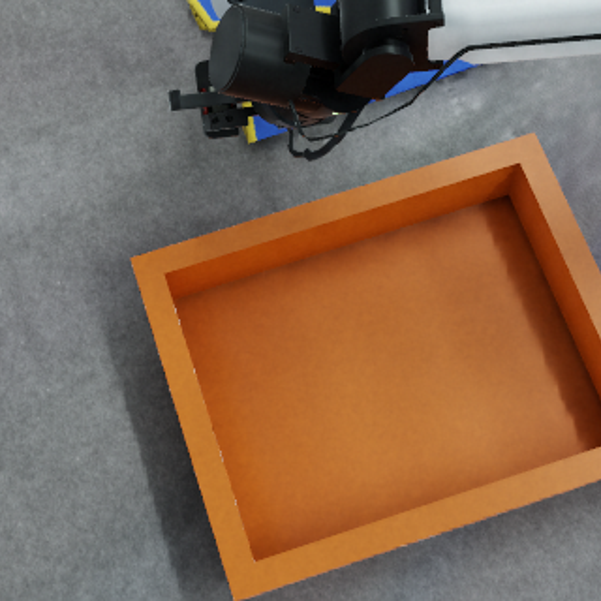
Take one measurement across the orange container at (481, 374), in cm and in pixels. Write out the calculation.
Actual size ≈ 27.9 cm
Edge pixels: (347, 191), (459, 527)
Size in pixels = √((459 − 347)² + (527 − 191)²) = 354 px
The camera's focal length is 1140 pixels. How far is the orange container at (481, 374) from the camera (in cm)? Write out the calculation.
Depth = focal length × actual size / size in pixels = 1140 × 27.9 / 354 = 89.8 cm
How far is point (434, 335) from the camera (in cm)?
93.7
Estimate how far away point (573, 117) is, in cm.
100.8
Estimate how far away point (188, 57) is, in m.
1.048
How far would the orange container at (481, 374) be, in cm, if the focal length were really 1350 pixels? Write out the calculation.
Depth = focal length × actual size / size in pixels = 1350 × 27.9 / 354 = 106.4 cm
